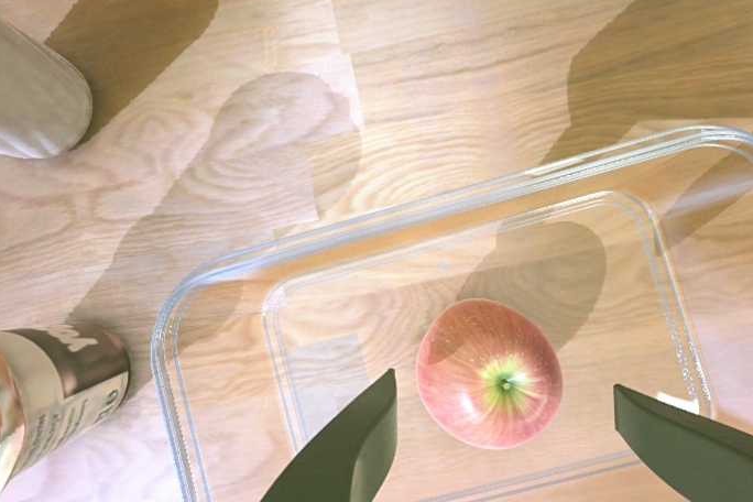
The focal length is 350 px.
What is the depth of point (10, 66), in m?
0.177
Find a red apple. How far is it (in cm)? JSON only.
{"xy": [479, 373], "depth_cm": 14.4}
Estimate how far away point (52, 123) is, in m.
0.205
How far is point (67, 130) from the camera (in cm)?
21.5
